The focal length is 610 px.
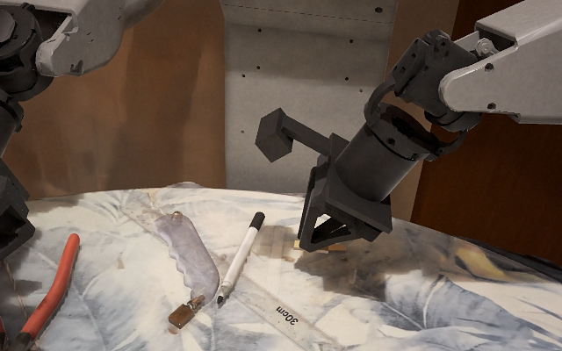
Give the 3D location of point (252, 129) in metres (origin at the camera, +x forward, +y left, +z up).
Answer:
(0.744, 0.035, 0.056)

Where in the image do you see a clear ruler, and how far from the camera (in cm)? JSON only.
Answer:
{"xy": [296, 325], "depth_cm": 57.8}

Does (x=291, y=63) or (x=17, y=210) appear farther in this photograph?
(x=291, y=63)

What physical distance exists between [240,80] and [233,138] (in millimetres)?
82

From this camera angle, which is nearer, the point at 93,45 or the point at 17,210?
the point at 17,210

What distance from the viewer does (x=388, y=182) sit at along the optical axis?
0.53 metres

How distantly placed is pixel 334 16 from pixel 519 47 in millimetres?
228

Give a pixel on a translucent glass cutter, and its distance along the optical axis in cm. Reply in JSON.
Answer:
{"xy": [190, 256], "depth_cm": 62.3}

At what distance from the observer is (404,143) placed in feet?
1.64

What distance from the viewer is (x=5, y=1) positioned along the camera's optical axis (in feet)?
1.85

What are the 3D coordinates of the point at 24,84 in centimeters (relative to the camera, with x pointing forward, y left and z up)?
(54.2, 22.9, 8.1)

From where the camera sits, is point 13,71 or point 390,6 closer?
point 13,71

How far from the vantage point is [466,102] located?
0.45 meters

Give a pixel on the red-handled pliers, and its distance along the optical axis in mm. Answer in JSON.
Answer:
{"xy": [58, 287], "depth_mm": 580}

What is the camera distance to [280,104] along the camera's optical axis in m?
0.72

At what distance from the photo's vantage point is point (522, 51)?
44.0 cm

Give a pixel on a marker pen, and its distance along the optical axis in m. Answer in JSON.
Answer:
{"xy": [230, 281], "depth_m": 0.605}

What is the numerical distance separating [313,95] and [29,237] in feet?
1.16

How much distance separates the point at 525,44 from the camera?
43.9cm

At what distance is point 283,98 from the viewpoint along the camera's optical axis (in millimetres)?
712

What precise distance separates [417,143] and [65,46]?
0.32m
